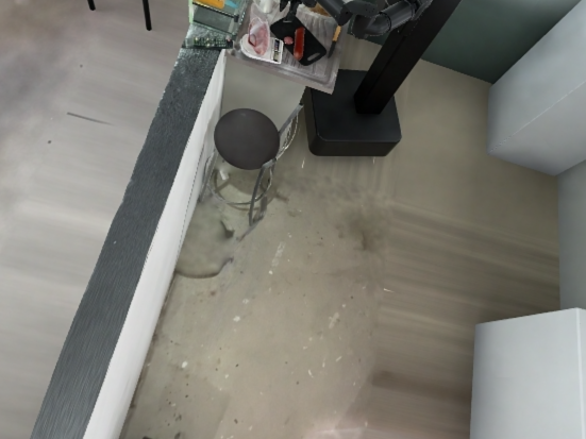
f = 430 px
the dark stool near (241, 138) camera distance ... 221 cm
d(the black cutting board near (275, 29), the dark stool near (241, 138)) ... 57 cm
point (147, 234) depth ... 159 cm
